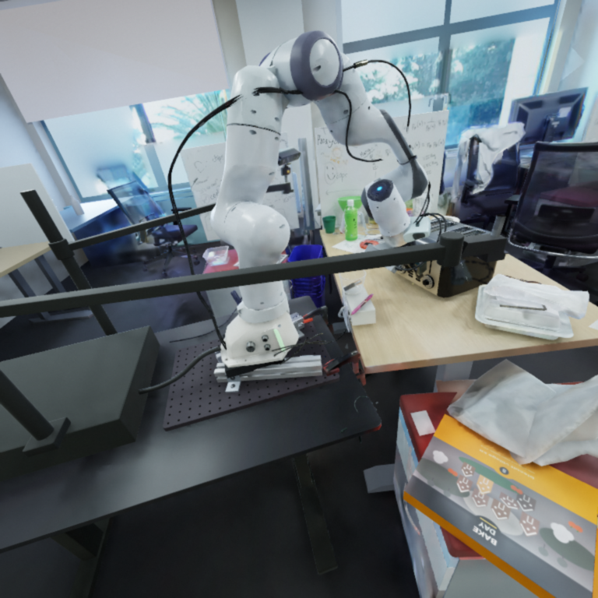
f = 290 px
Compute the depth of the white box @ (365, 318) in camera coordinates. About 92.4 cm.
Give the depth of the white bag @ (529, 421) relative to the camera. About 69.9 cm.
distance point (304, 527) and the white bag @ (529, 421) About 90.1 cm.
